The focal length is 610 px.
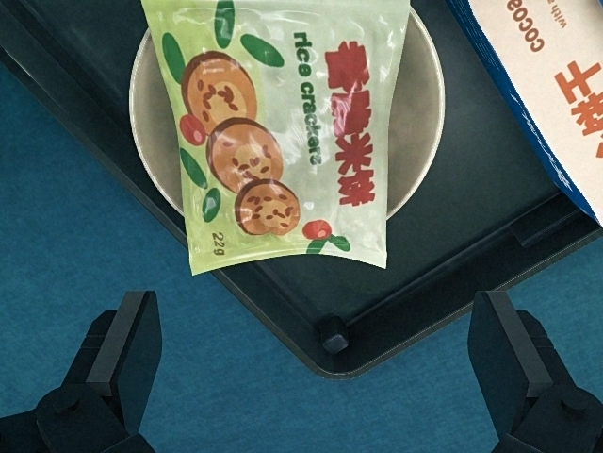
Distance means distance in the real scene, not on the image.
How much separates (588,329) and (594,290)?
2.9cm

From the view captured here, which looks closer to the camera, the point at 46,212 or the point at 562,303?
the point at 46,212

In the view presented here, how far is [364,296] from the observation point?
34.2 centimetres

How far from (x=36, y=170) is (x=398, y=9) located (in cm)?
19.6

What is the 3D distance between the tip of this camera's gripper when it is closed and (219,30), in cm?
9.8

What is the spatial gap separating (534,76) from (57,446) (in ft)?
0.681

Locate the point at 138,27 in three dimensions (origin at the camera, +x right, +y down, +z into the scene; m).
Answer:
(-0.072, -0.088, 0.269)

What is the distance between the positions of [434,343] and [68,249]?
215 millimetres

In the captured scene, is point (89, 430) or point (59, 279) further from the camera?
point (59, 279)

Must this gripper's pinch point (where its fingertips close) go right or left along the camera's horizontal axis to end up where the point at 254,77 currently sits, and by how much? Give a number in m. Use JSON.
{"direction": "left", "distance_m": 0.019}

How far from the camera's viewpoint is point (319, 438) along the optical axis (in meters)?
0.399

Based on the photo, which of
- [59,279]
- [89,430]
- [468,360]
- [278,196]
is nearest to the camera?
[89,430]

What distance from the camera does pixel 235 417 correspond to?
0.388 metres

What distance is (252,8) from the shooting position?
8.01 inches

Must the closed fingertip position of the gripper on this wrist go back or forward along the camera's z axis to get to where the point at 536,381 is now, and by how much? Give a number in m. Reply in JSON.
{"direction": "back", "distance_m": 0.043}

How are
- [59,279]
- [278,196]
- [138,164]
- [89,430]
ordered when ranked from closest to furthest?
1. [89,430]
2. [278,196]
3. [138,164]
4. [59,279]

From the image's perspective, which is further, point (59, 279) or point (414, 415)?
point (414, 415)

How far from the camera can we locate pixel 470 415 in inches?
15.47

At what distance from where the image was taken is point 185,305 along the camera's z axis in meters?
0.345

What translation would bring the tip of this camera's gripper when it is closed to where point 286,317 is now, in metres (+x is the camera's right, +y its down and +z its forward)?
(-0.011, 0.027, 0.156)

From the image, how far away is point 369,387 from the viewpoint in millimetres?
379

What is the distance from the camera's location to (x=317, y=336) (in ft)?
1.141

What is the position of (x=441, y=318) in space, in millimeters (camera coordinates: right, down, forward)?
(71, 47, 309)

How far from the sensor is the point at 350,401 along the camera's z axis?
0.384m

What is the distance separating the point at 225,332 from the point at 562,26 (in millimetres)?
235

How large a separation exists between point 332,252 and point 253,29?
0.093 meters

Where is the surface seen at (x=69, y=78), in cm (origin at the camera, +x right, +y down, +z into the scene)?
(-10.5, -6.7, 27.5)
